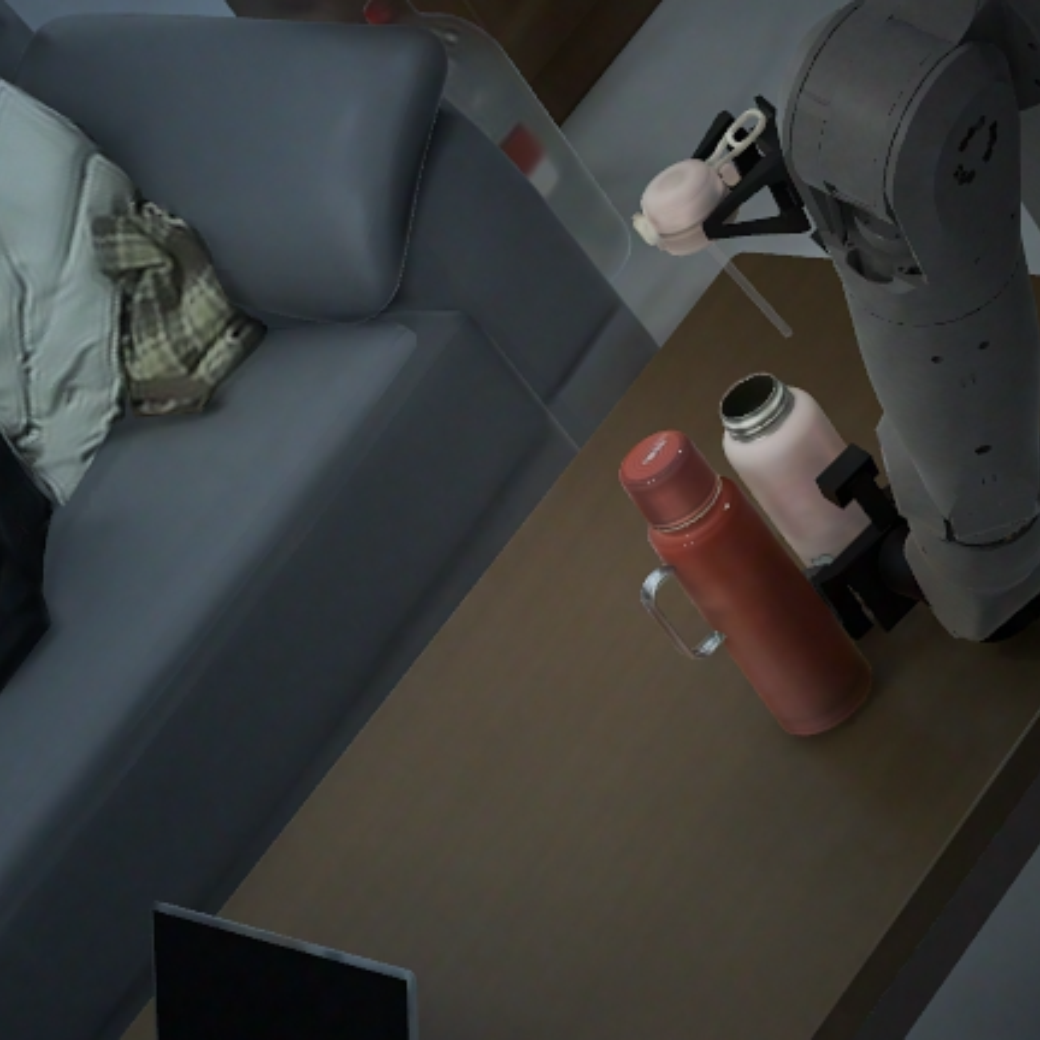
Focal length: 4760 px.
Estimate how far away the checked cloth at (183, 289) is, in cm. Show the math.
Real span ≈ 19.9 cm
Endpoints: (171, 214), (204, 407)
Span in pixels = sqrt((204 - 171)^2 + (407 - 214)^2) = 196 px
Distance from the camera = focal length * real span / span in pixels = 4760 * 19.9 / 196 = 483.3 cm
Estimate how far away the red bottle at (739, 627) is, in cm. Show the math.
Real span ≈ 10.4 cm
Endpoints: (697, 659), (806, 579)
Span in pixels = sqrt((806 - 697)^2 + (659 - 579)^2) = 135 px
Distance from the camera = focal length * real span / span in pixels = 4760 * 10.4 / 135 = 366.7 cm
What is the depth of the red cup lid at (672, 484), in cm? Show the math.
Real span ≈ 7.5 cm
Endpoints: (641, 440), (697, 519)
Span in pixels = sqrt((697 - 641)^2 + (519 - 440)^2) = 97 px
Distance from the camera = focal length * real span / span in pixels = 4760 * 7.5 / 97 = 368.0 cm
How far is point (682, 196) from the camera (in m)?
3.604
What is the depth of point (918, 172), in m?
2.755
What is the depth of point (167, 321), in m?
4.708
